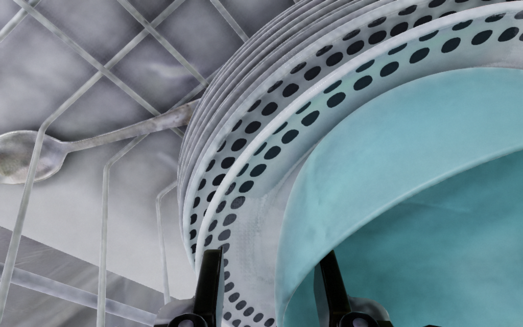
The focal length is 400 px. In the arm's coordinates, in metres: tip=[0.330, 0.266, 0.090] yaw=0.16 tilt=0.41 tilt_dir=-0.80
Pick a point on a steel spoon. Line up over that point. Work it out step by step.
Steel spoon: pixel (59, 149)
Spot straight below the gripper: (249, 200)
Gap right in the image ≈ -0.100 m
Gap up in the image ≈ -0.015 m (measured parallel to the ground, though from here the point appears above the landing spot)
Image right, in the arm's axes = (cos(yaw), sin(yaw)) = (cos(0.16), sin(0.16)) = (0.987, 0.159)
Image up, in the arm's axes = (-sin(yaw), cos(yaw)) = (-0.159, 0.987)
Move = gap right * image right + gap up * image up = -0.100 * (0.987, 0.159) + (-0.015) * (-0.159, 0.987) = (-0.096, -0.031) m
New position = tip + move = (0.330, 0.266) + (-0.096, -0.031) = (0.234, 0.235) m
Length of the move = sqrt((-0.096)^2 + (-0.031)^2) = 0.101 m
Lined up already (within 0.02 m)? 0.101 >= 0.02, so no
